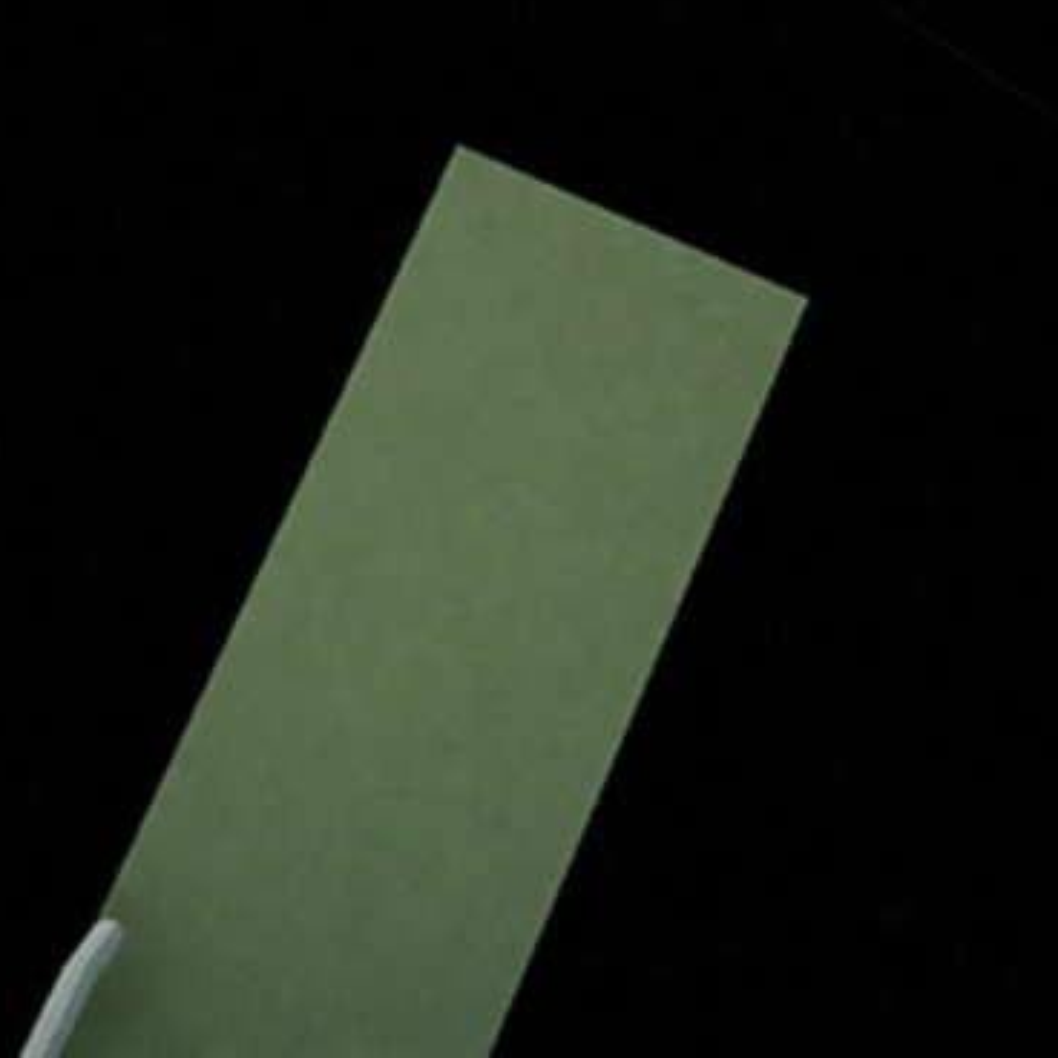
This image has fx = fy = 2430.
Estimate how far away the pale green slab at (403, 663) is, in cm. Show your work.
Actual span ≈ 5.3 cm
Edge pixels: (247, 595), (615, 756)
Apparent span = √((615 − 247)² + (756 − 595)²) = 402 px
Depth = focal length × actual span / apparent span = 2430 × 5.3 / 402 = 32.0 cm
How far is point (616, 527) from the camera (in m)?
0.332
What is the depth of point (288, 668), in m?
0.318
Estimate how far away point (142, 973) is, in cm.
30.5
